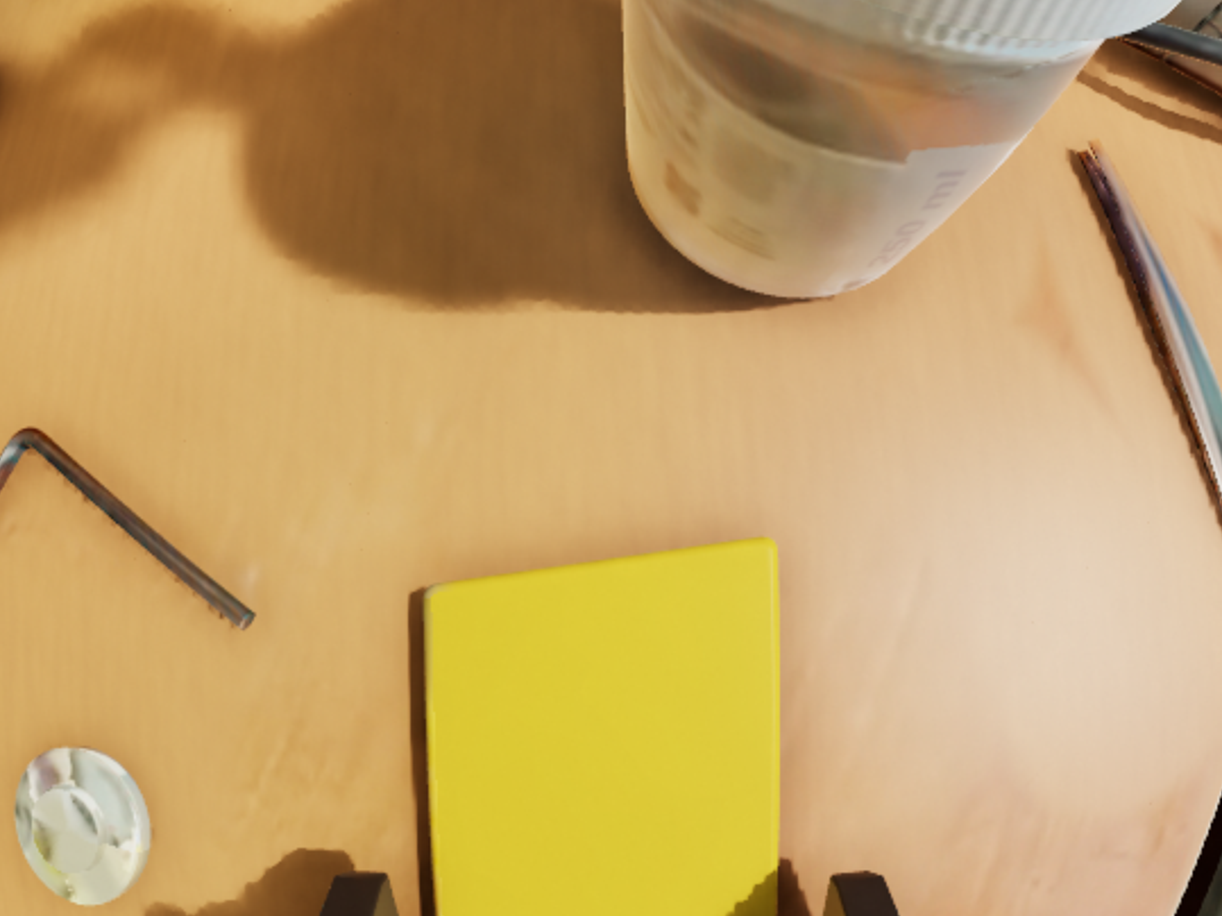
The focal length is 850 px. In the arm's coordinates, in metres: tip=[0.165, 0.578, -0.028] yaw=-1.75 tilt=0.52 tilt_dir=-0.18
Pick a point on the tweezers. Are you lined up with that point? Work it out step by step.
Tweezers: pixel (1191, 393)
Going straight down, the gripper lands at: (610, 900)
Offset right in the image ≈ 0.122 m
Offset up in the image ≈ 0.092 m
Image right, in the arm's axes = (cos(yaw), sin(yaw)) = (cos(-1.75), sin(-1.75)) = (-0.178, -0.984)
Image up, in the arm's axes = (-sin(yaw), cos(yaw)) = (0.984, -0.178)
Move = offset right × image right + offset up × image up = 0.122 × (-0.178, -0.984) + 0.092 × (0.984, -0.178) = (0.069, -0.136) m
Target = tip + move = (0.165, 0.578) + (0.069, -0.136) = (0.234, 0.442) m
Distance to move = √(0.069² + (-0.136)²) = 0.153 m
Lined up (within 0.02 m)? 0.153 ≥ 0.02, so no
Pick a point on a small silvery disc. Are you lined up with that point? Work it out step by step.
Small silvery disc: pixel (64, 787)
Going straight down, the gripper lands at: (610, 900)
Offset right in the image ≈ -0.103 m
Offset up in the image ≈ 0.014 m
Image right, in the arm's axes = (cos(yaw), sin(yaw)) = (cos(-1.75), sin(-1.75)) = (-0.178, -0.984)
Image up, in the arm's axes = (-sin(yaw), cos(yaw)) = (0.984, -0.178)
Move = offset right × image right + offset up × image up = -0.103 × (-0.178, -0.984) + 0.014 × (0.984, -0.178) = (0.032, 0.099) m
Target = tip + move = (0.165, 0.578) + (0.032, 0.099) = (0.197, 0.677) m
Distance to move = √(0.032² + 0.099²) = 0.104 m
Lined up (within 0.02 m)? 0.104 ≥ 0.02, so no
